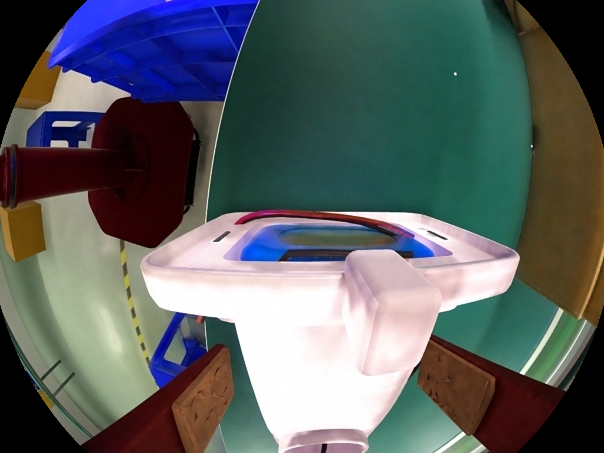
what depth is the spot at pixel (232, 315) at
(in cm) roughly 3.4 cm
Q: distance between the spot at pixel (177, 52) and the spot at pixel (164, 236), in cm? roughly 59.3 cm
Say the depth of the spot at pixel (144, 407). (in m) roughly 0.024 m
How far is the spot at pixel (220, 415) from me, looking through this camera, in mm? roughly 47 mm
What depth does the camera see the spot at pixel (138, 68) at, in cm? roughly 22.9 cm
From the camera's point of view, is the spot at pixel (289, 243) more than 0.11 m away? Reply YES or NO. NO
